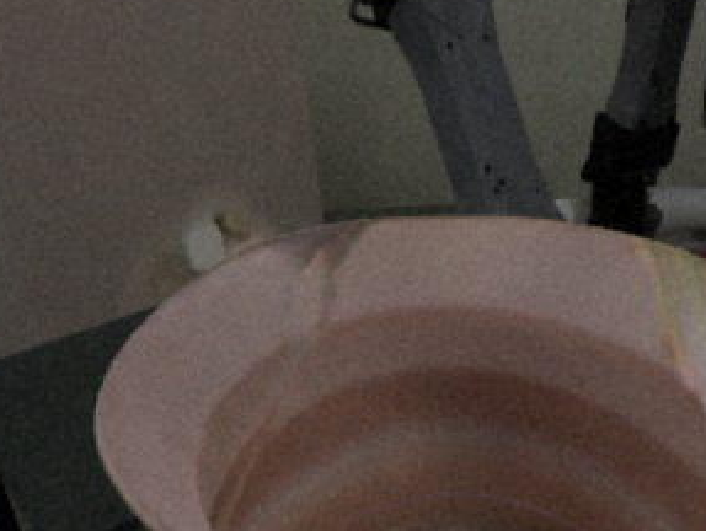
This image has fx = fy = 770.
depth separation the spot at pixel 638,330 to the spot at pixel 618,52 (cm) ... 178.8
depth separation the spot at pixel 677,406 to the spot at pixel 517,197 (cm) ... 27.7
depth separation the spot at pixel 601,340 to the spot at pixel 372,431 (cm) ... 3.6
lens-to-spot at pixel 697,487 distance (cm) ... 21.2
